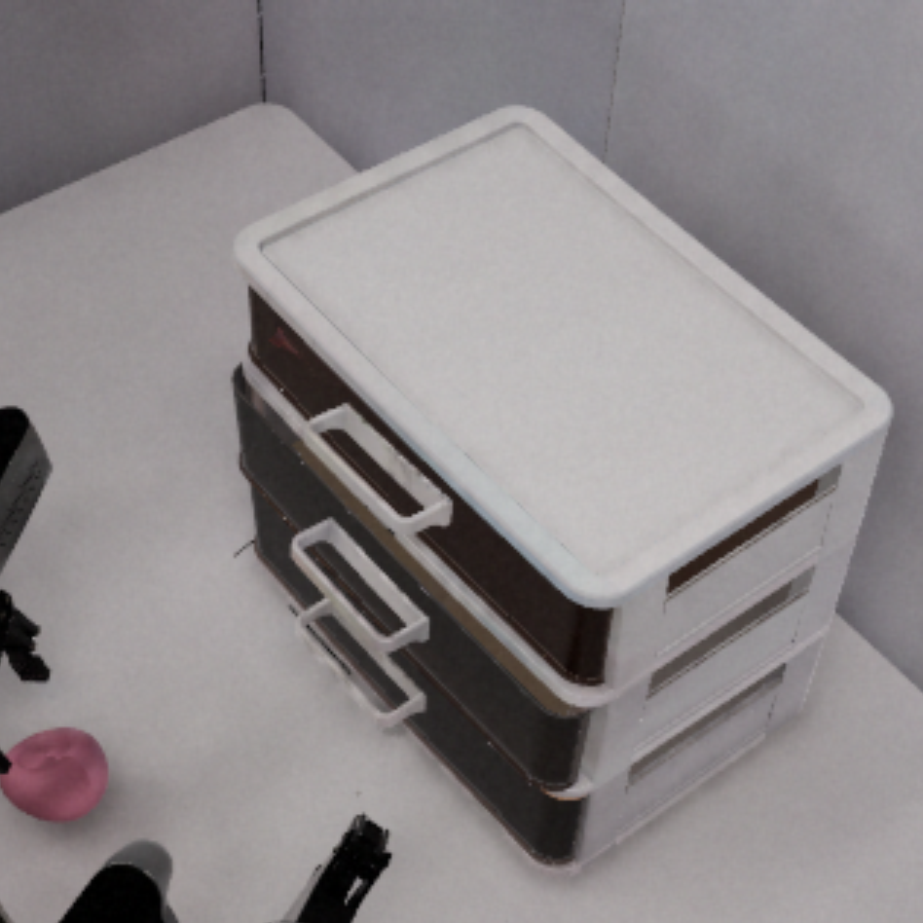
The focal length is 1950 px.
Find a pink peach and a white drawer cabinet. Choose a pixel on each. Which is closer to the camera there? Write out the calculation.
Pink peach: at (48, 784), depth ≈ 119.1 cm
White drawer cabinet: at (562, 652), depth ≈ 107.0 cm
Depths: 107.0 < 119.1
Answer: white drawer cabinet
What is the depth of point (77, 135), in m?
1.60
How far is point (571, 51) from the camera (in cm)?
134.5
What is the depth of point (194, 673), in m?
1.31
